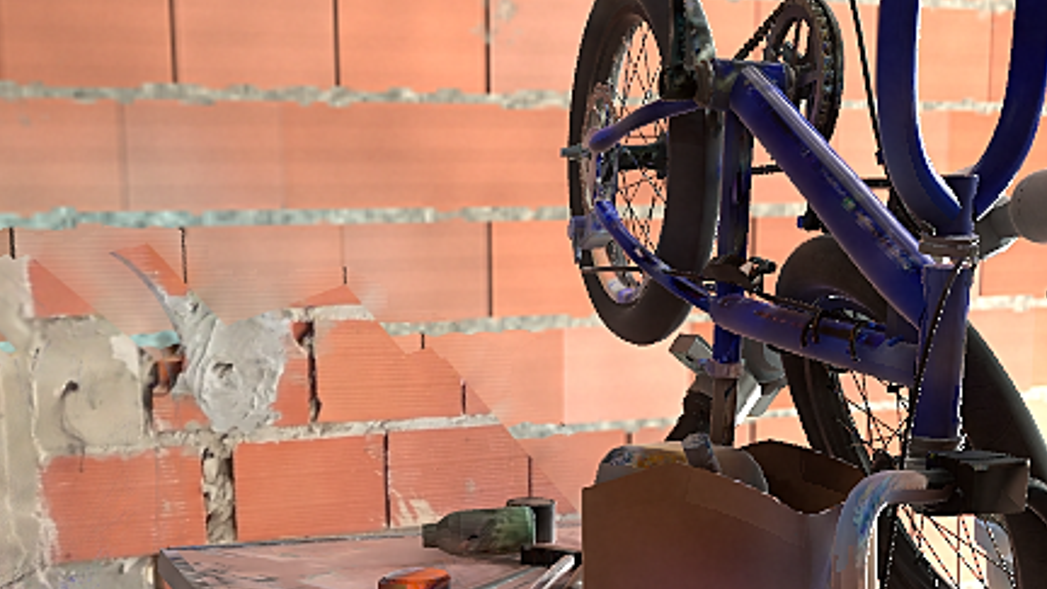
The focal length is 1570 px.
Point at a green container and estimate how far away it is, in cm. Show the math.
Position in the image: (488, 527)
Endpoints: (441, 534), (535, 529)
Size in the image = √((535 − 441)² + (534 − 529)²) = 94 px
True size ≈ 11.2 cm
Depth = focal length × true size ÷ size in the image = 1570 × 11.2 ÷ 94 = 187.1 cm
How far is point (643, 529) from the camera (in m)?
1.15
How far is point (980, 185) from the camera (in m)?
1.06
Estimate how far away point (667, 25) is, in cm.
153.7
